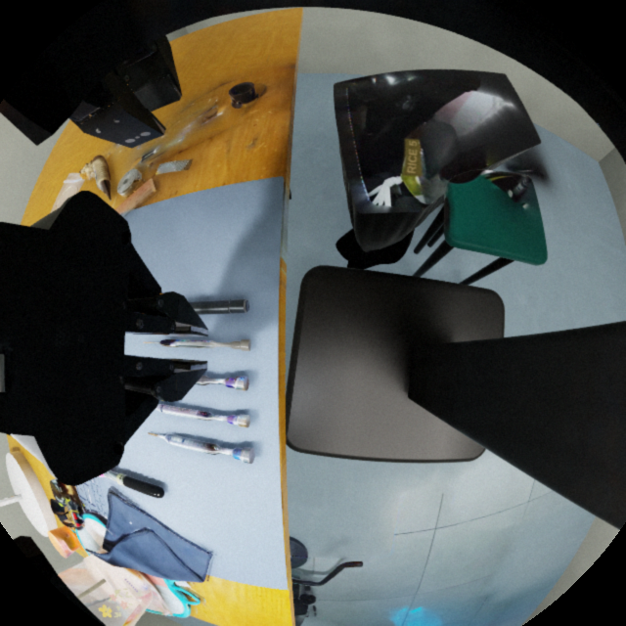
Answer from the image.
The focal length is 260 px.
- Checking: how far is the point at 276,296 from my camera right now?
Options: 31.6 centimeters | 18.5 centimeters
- 18.5 centimeters
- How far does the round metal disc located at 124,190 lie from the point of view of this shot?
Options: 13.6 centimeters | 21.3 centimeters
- 21.3 centimeters
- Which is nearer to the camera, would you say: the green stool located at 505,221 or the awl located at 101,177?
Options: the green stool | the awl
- the awl
